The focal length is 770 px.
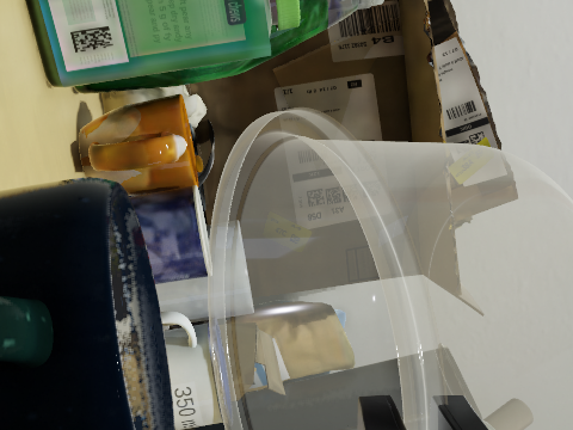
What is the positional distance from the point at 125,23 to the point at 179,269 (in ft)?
0.654

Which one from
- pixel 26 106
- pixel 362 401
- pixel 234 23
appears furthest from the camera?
pixel 234 23

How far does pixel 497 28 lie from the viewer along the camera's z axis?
993 mm

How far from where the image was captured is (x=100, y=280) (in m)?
0.179

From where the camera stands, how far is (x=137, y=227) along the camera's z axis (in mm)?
246

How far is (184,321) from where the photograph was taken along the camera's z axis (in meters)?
0.668

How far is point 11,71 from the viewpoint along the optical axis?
18.93 inches

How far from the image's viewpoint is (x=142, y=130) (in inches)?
25.26

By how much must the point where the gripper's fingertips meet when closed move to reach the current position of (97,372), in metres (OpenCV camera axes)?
(-0.069, -0.014, 0.007)

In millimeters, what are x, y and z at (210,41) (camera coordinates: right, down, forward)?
(-56, -128, 570)

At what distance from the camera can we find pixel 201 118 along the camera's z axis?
0.807 metres

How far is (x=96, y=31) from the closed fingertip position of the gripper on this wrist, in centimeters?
46.2

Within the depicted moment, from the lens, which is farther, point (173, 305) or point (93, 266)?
point (173, 305)

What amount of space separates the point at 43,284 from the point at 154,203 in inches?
18.00

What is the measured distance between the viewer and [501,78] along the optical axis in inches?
40.09

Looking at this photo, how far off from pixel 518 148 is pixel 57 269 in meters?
0.959

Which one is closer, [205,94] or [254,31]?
[254,31]

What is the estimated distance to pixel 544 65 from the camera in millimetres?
1019

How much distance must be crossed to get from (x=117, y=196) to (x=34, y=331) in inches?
2.31

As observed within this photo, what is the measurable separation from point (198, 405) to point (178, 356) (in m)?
0.046

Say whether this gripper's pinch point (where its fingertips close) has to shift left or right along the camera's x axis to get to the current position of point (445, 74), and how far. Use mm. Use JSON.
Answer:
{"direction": "right", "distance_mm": 135}

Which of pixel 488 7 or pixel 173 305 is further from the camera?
pixel 488 7

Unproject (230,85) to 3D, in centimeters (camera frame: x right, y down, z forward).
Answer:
(-5.8, -13.4, 80.0)

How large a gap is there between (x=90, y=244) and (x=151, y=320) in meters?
0.074

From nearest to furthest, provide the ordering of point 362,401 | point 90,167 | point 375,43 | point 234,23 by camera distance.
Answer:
point 362,401 < point 234,23 < point 90,167 < point 375,43

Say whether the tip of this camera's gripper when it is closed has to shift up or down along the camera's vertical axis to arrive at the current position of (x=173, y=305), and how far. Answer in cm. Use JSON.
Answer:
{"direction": "down", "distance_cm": 3.3}

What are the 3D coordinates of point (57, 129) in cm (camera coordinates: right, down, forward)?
(-17.5, -6.5, 58.6)
